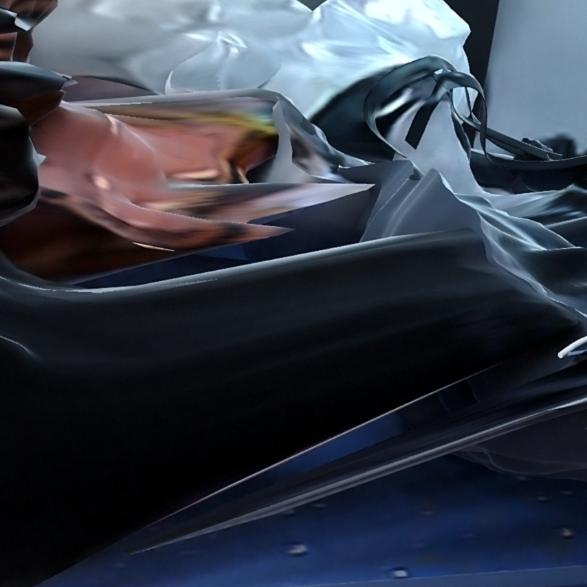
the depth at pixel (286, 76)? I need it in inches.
37.8
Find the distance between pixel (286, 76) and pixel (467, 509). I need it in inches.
20.3
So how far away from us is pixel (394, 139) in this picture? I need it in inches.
36.9
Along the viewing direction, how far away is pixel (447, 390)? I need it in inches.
23.4
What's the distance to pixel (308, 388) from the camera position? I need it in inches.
19.4
